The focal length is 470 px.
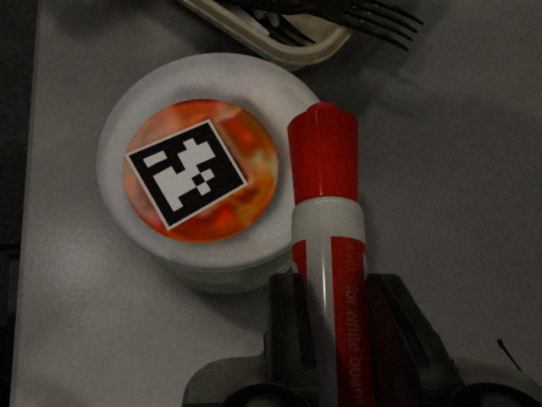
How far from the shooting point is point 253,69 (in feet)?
0.712

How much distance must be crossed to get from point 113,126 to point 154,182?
0.126ft

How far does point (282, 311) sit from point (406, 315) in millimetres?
21

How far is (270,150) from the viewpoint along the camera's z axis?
0.193 meters

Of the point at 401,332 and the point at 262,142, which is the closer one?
the point at 401,332

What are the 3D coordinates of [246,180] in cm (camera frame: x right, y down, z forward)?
(-1.0, -0.9, 18.7)

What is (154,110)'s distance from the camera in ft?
0.682

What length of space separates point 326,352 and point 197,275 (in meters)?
0.122

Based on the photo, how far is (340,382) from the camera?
9.1 cm

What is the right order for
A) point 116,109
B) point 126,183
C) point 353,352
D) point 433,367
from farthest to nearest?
point 116,109, point 126,183, point 353,352, point 433,367

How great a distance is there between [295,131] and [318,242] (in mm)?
31

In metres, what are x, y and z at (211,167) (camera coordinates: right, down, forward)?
(-0.024, -0.014, 0.189)

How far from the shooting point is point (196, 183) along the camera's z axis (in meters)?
0.186

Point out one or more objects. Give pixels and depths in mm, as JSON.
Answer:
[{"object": "black fork", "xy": [337, 7], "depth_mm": 250}, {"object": "round container", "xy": [180, 189], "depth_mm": 185}]

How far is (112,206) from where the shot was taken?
191 mm

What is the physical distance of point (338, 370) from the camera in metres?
0.092

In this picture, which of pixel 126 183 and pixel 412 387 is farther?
pixel 126 183

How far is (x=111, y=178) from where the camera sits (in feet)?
0.641
